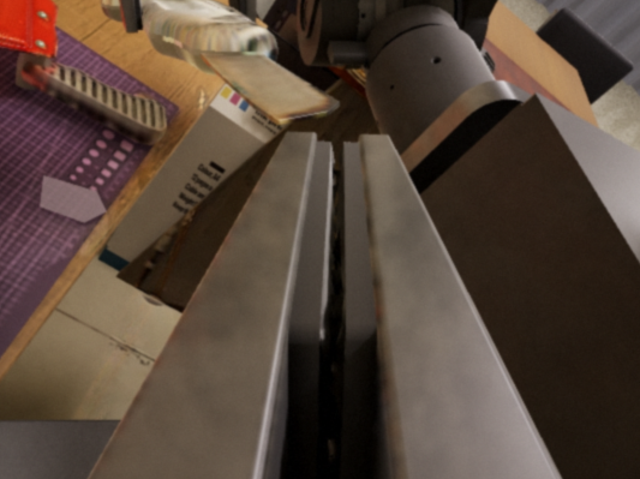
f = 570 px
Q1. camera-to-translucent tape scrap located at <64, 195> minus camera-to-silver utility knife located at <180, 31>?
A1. 27.2 cm

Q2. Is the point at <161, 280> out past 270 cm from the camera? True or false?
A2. false

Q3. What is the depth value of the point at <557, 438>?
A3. 22.0 cm

